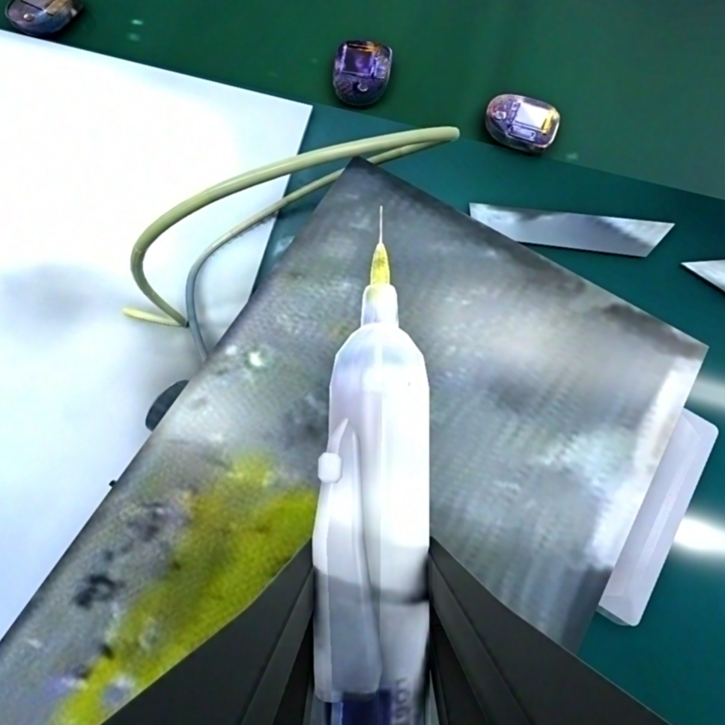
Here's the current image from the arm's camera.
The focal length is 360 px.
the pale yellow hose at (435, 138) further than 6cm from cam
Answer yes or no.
yes
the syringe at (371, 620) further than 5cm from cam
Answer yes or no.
yes
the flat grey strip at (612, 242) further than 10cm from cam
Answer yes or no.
yes
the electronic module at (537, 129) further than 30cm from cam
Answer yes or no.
no
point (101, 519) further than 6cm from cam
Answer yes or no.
yes
